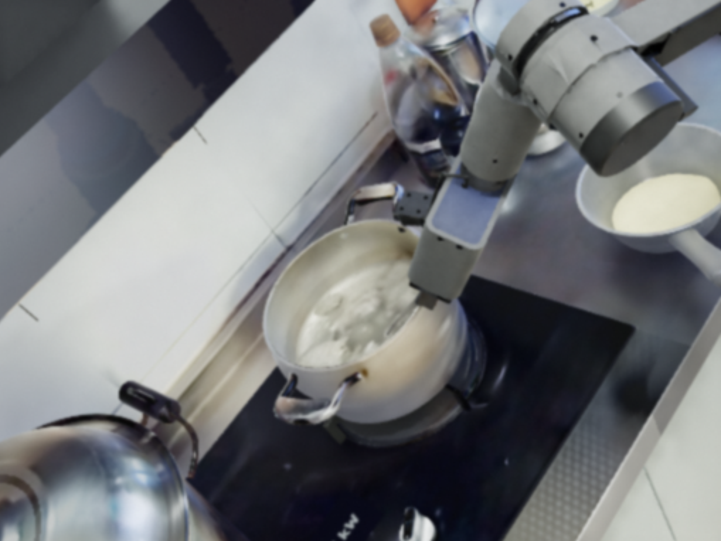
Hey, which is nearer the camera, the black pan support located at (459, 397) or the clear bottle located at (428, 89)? Going with the black pan support.
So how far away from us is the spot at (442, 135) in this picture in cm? The spot at (442, 135) sits about 106.9 cm away.
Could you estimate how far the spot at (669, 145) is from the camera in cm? 95.0 cm.
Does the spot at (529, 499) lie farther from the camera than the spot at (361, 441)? No.
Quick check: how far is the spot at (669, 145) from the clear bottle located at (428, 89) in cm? About 31.4 cm, straight-line.
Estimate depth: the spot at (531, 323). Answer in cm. It's about 92.3 cm away.
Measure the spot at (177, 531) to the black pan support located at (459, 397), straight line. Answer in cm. 35.0 cm
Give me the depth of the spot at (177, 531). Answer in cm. It's about 62.7 cm away.
